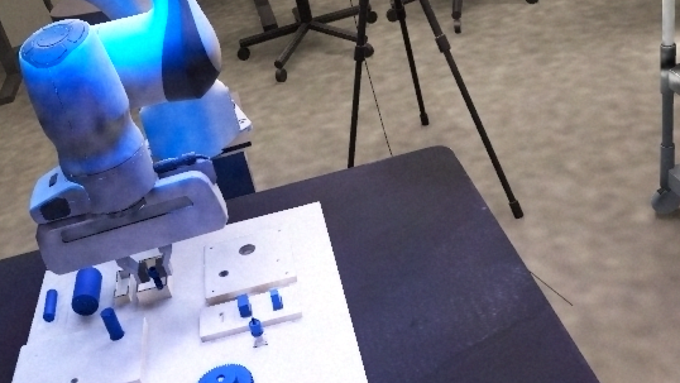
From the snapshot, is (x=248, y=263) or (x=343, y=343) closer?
(x=343, y=343)

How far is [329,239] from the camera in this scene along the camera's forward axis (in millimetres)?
1017

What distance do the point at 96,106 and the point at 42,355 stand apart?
0.334m

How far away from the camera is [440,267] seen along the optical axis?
0.941 metres

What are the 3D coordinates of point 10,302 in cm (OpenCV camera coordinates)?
(-43.5, 14.7, 104.4)

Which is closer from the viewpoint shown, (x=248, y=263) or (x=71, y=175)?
(x=71, y=175)

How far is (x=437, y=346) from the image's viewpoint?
83.7 cm

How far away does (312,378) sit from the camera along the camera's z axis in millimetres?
823

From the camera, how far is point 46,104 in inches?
28.91

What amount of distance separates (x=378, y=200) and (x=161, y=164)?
348mm

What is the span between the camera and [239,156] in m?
1.276

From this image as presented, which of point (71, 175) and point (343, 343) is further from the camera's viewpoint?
point (343, 343)

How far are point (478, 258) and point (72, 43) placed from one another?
19.82 inches

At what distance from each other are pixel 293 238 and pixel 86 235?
28.5 cm

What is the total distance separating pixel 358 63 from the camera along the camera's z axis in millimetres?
2186

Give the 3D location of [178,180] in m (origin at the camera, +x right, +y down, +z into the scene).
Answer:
(-0.167, -0.012, 0.826)

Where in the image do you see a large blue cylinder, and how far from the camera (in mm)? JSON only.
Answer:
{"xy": [91, 293], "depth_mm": 968}

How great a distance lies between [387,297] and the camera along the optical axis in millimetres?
914
